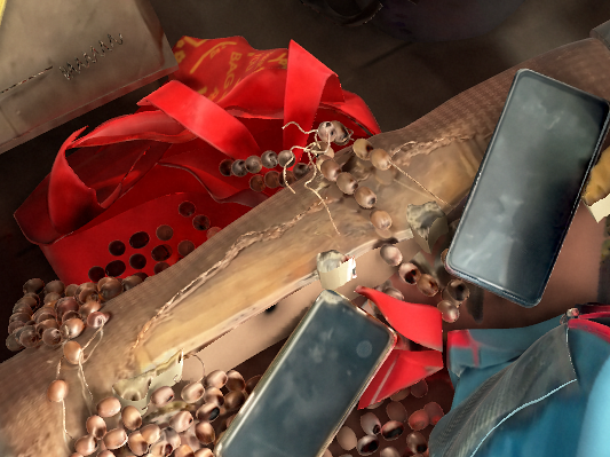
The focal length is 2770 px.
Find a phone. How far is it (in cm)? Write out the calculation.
Position in the image: (293, 389)
Opposite edges: (267, 368), (345, 421)
Size in pixels = √((345 - 267)² + (421 - 368)²) = 94 px
Real size ≈ 6.4 cm
Distance from the camera = focal length × real size / size in pixels = 2770 × 6.4 / 94 = 188.6 cm
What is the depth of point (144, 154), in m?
2.198
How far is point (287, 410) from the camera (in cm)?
186.8
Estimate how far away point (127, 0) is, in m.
2.181
